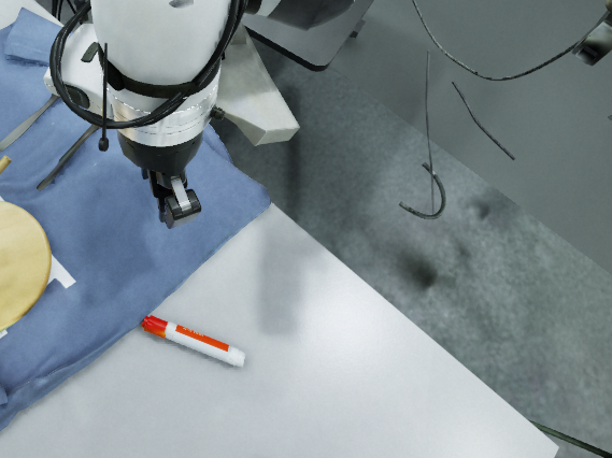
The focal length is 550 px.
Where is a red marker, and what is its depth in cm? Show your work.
Position in the image: (195, 343)
Endpoints: (165, 328), (244, 360)
Size in pixels = √((244 − 165)² + (360 − 328)²) = 85 px
Real size ≈ 9.3 cm
Distance from the camera = focal length × real size ÷ size in pixels = 550 × 9.3 ÷ 85 = 60.2 cm
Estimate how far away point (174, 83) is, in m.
0.363
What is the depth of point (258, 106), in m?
0.450
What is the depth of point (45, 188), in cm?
69.7
